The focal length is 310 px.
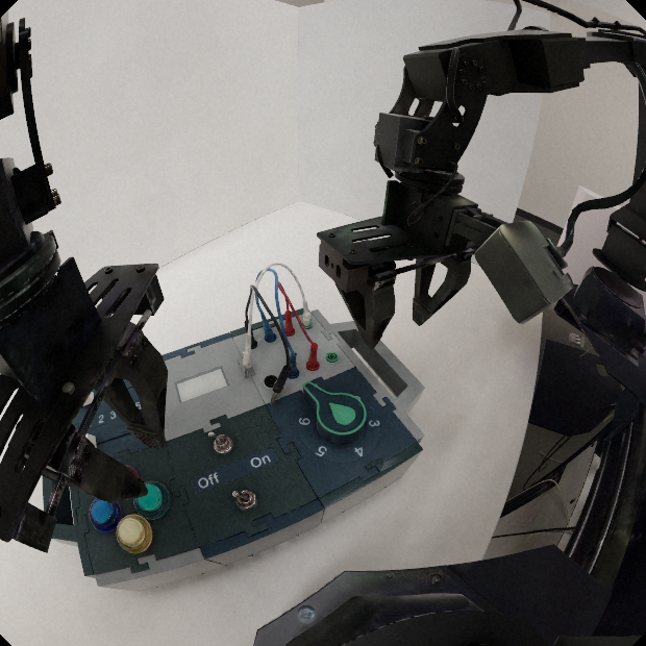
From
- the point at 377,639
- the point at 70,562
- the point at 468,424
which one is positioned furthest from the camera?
the point at 468,424

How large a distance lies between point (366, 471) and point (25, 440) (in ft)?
0.749

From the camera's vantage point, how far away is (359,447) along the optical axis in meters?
0.244

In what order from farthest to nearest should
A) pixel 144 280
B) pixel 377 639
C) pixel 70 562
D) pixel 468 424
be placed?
pixel 468 424
pixel 70 562
pixel 144 280
pixel 377 639

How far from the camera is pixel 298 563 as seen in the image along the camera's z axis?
227 millimetres

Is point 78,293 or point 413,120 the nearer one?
point 78,293

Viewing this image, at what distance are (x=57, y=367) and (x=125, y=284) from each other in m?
0.063

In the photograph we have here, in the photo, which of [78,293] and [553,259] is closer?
[78,293]

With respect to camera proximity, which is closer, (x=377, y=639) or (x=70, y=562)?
(x=377, y=639)

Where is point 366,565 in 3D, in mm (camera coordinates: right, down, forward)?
(41, 230, 227)

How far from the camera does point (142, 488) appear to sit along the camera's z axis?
0.448 ft

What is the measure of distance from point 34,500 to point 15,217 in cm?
39.9

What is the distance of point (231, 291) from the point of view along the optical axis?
0.539m

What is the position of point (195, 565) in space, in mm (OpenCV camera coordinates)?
(-96, 183, 167)

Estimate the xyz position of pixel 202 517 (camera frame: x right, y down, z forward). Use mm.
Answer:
(-92, 148, 189)

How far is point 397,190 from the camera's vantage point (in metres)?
0.193

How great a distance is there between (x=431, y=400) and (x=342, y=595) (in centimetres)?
28.2

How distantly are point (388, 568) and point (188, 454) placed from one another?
21.6 centimetres

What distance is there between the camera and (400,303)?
20.90 inches

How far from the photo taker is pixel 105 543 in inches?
6.09

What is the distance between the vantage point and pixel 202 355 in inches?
12.36

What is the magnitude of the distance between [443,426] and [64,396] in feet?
1.232

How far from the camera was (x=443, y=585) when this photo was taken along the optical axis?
0.138m
